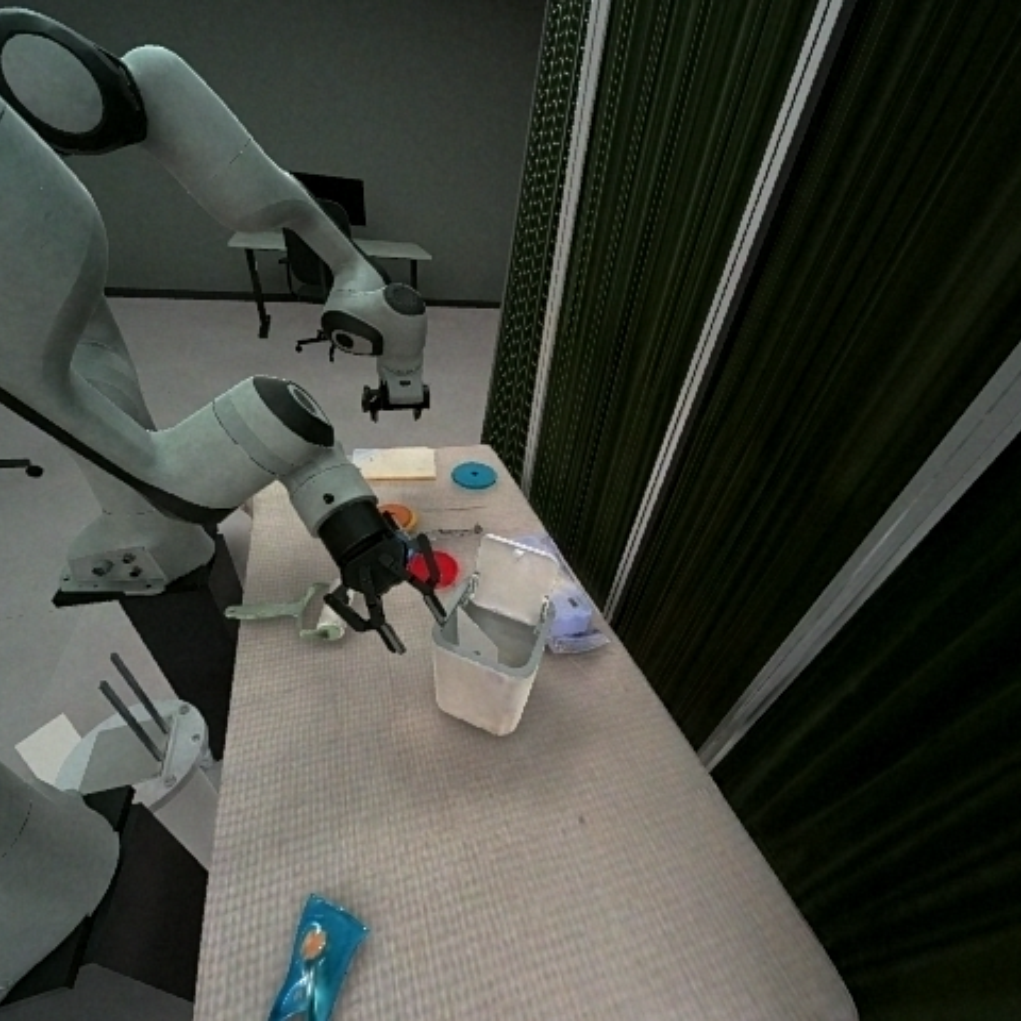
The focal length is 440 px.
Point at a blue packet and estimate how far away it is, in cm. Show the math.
Location: (326, 968)
Endpoints: (291, 957), (344, 974)
Size in pixels = √((344 − 291)² + (974 − 957)²) = 56 px
Physical size ≈ 5.2 cm
Depth = focal length × physical size / size in pixels = 440 × 5.2 / 56 = 40.9 cm
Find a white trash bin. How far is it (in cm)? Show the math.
Location: (524, 626)
Endpoints: (462, 718), (520, 544)
Size in pixels = √((520 − 462)² + (718 − 544)²) = 183 px
Physical size ≈ 26.2 cm
Depth = focal length × physical size / size in pixels = 440 × 26.2 / 183 = 63.0 cm
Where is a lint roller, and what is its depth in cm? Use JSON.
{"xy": [332, 626], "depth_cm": 70.2}
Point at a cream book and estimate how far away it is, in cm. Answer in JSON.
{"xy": [394, 471], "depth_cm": 113.3}
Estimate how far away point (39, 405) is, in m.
0.315
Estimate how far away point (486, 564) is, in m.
0.618
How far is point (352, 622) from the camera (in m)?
0.488
